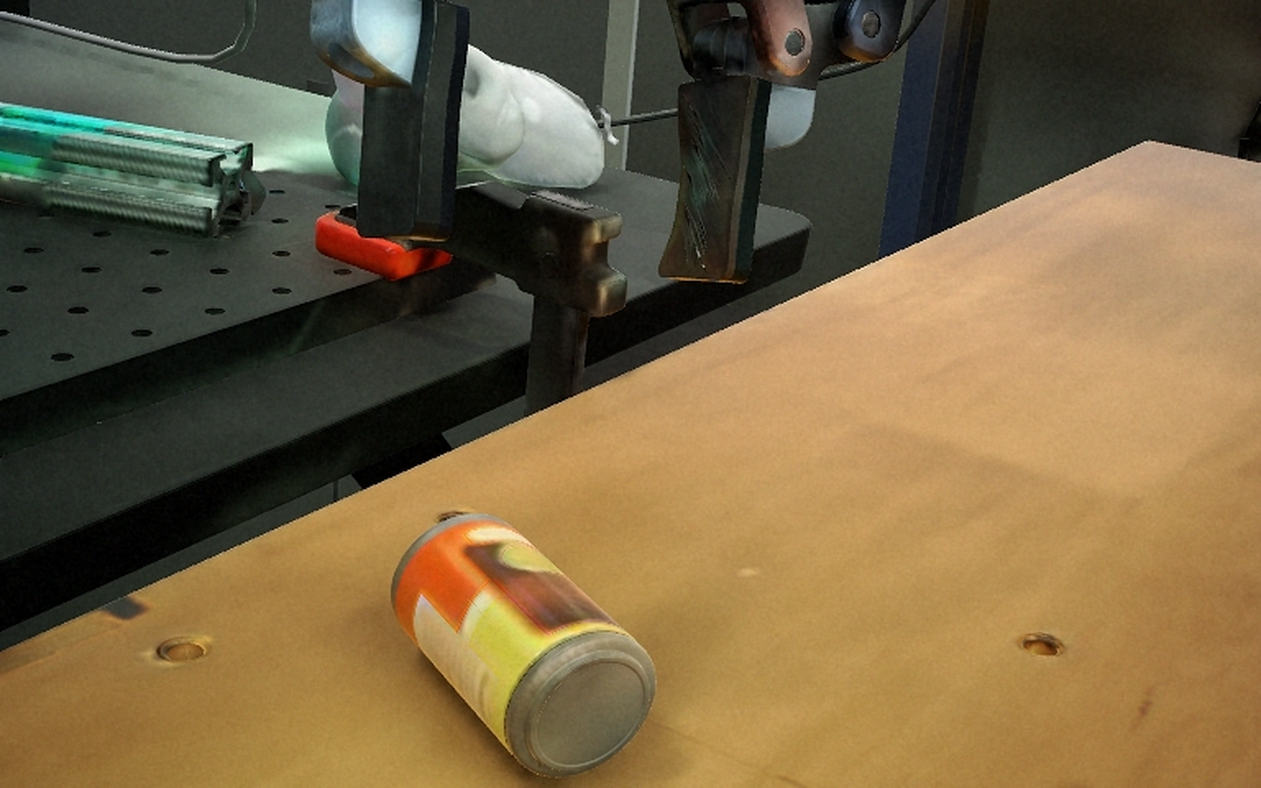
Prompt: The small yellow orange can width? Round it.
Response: 3 centimetres

